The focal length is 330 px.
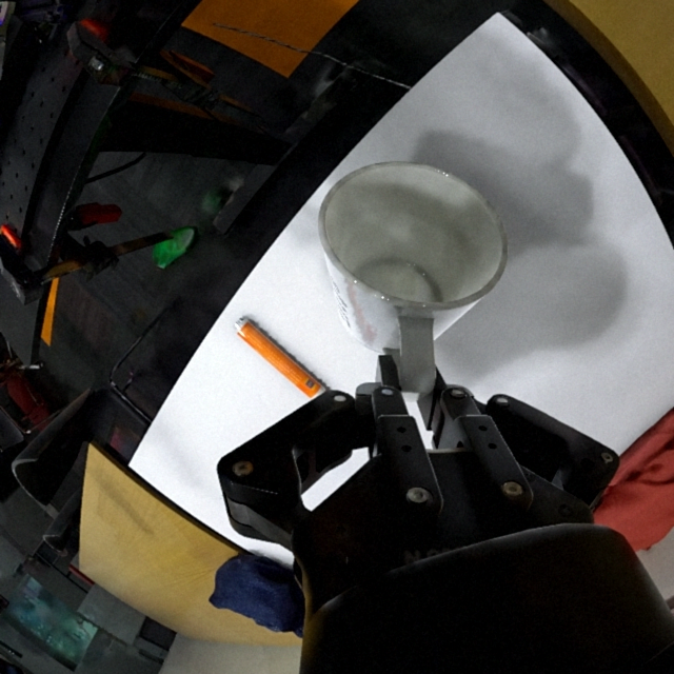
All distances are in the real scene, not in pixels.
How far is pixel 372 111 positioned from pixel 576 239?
796mm

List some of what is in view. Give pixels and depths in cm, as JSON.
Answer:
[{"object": "orange marker", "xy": [290, 364], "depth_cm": 30.1}, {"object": "chair", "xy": [88, 416], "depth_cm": 87.5}, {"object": "white mug", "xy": [417, 275], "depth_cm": 23.4}]

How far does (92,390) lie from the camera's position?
73.9cm

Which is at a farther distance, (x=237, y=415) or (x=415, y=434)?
(x=237, y=415)

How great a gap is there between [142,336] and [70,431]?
42.9cm

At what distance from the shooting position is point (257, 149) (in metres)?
0.64

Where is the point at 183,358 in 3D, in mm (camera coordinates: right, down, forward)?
(-630, 89, 1270)

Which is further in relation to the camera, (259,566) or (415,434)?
(259,566)

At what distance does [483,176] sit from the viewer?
214 mm

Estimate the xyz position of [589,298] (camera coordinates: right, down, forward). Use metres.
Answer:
(0.223, -0.034, 0.235)

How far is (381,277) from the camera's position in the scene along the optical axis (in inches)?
9.19

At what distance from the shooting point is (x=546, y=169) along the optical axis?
0.656 ft

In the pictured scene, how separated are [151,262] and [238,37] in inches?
33.99

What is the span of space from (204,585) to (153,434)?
2.008 ft

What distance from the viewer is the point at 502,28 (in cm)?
15.5

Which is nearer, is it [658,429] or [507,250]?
[507,250]

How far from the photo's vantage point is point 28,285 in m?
0.20

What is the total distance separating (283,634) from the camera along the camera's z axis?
32.04 inches
